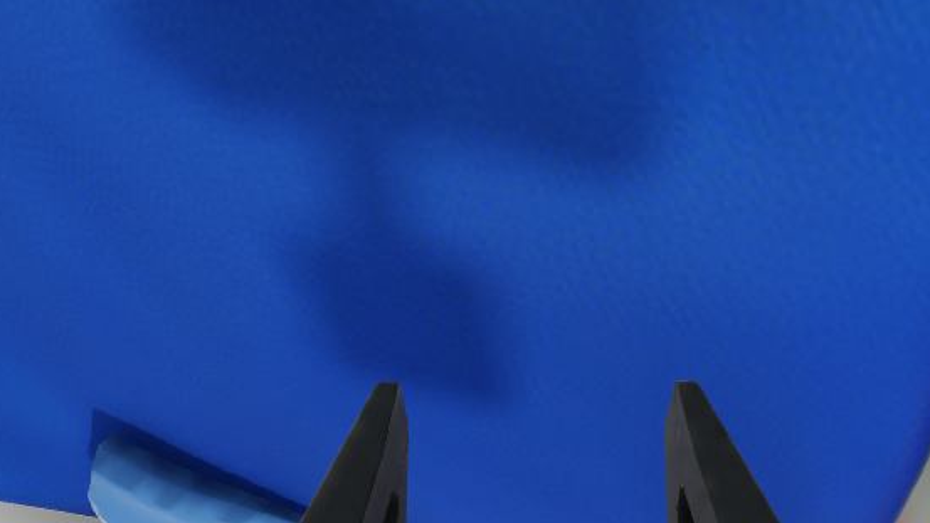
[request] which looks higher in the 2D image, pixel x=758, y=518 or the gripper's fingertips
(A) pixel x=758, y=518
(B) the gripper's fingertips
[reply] B
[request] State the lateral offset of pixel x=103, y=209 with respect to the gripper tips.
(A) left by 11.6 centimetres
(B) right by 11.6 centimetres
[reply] A
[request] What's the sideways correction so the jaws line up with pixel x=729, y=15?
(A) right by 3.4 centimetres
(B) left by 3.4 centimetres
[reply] A
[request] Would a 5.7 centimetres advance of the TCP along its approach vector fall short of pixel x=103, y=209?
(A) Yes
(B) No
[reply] A
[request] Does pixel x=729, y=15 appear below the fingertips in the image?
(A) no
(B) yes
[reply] A
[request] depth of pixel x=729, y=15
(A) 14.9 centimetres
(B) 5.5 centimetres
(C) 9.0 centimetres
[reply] A
